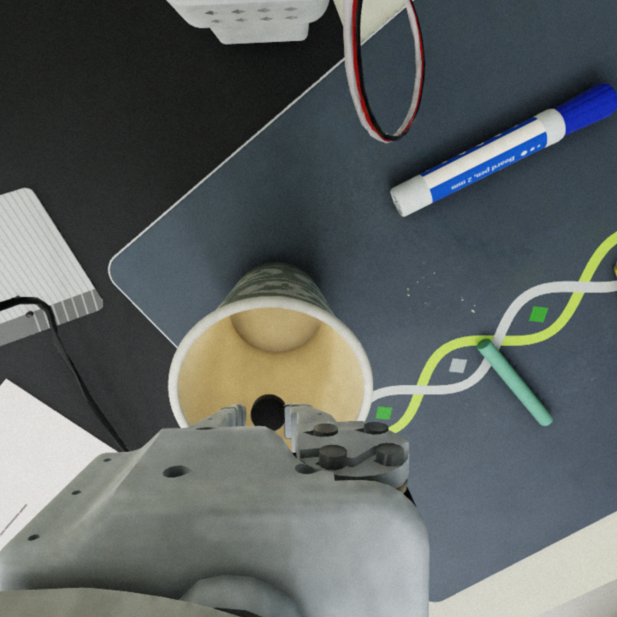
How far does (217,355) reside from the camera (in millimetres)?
228

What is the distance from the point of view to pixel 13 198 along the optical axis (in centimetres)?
23.9

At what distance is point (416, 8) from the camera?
0.22m

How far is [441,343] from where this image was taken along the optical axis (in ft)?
0.93

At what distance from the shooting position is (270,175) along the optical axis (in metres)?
0.24

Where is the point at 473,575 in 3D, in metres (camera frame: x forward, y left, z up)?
(0.363, -0.138, -0.223)

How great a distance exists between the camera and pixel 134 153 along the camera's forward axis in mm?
235

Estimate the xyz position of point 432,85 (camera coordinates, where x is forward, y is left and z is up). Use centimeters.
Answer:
(22.9, -6.5, 11.6)

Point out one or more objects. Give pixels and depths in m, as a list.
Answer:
- green chalk stick (501, 362): 0.280 m
- blue white marker (549, 127): 0.223 m

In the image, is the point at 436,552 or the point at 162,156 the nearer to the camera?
the point at 162,156

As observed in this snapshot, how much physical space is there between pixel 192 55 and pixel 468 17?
5.47 inches

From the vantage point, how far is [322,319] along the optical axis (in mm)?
163

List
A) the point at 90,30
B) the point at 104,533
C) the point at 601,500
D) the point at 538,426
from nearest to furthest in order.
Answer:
the point at 104,533 < the point at 90,30 < the point at 538,426 < the point at 601,500

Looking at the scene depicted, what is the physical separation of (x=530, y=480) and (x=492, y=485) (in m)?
0.03

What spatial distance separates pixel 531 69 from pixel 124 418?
1.048 ft

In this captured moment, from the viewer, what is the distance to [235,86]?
0.742 ft

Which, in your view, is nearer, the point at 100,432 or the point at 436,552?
the point at 100,432

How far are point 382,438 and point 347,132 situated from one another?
0.644 feet
